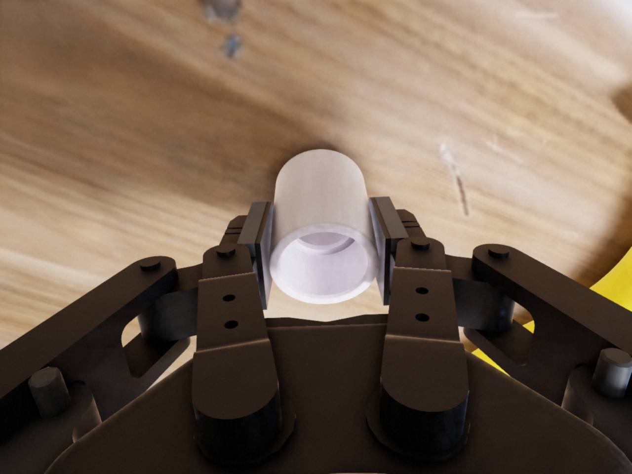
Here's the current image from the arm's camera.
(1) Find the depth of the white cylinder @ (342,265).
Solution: 6.1in
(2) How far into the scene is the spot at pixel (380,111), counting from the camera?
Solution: 6.3in
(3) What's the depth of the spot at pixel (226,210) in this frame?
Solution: 7.3in
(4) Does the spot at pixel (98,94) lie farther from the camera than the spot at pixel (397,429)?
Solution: yep
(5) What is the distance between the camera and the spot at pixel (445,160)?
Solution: 6.8in
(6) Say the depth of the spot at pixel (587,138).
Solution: 6.6in
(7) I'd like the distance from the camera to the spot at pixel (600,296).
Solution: 3.6in
